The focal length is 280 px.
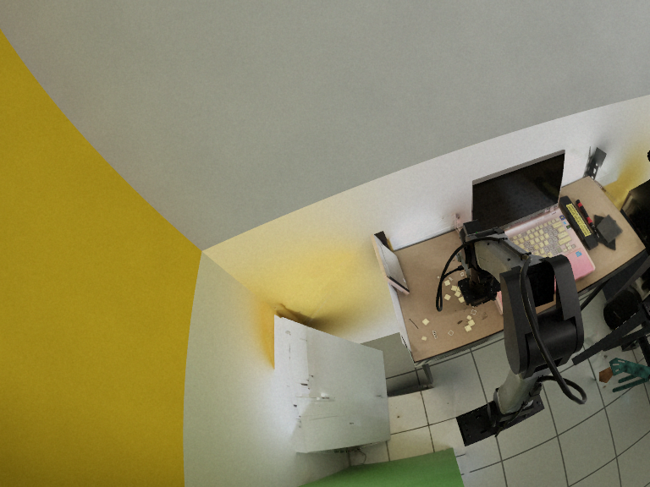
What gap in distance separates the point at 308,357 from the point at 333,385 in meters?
0.17

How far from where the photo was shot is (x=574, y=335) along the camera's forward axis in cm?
21.6

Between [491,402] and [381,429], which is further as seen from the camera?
[381,429]

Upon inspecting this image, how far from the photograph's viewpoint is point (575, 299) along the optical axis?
0.22 meters

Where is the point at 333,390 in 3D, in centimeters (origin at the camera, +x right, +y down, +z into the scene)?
(3.8, 62.3, 107.7)

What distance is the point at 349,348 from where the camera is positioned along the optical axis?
126.9 centimetres

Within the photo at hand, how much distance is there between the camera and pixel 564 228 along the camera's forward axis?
2.056ft

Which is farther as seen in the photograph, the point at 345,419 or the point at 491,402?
the point at 345,419

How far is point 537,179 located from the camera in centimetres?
58.8

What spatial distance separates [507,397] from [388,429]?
1035 mm

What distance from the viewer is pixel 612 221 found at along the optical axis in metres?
0.55

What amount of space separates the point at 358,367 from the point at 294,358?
37.1 cm

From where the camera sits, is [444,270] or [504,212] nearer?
[444,270]

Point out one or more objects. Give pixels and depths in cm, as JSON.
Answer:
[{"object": "white rectangular slab", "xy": [338, 366], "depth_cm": 116.3}, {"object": "long black box", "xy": [582, 232], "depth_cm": 59.3}]

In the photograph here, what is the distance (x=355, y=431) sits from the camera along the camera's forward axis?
1022 millimetres

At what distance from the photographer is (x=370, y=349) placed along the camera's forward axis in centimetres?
136.2

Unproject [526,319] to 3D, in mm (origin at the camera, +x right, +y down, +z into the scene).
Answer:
(220, 83, 243)

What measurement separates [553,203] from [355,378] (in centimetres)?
107.9
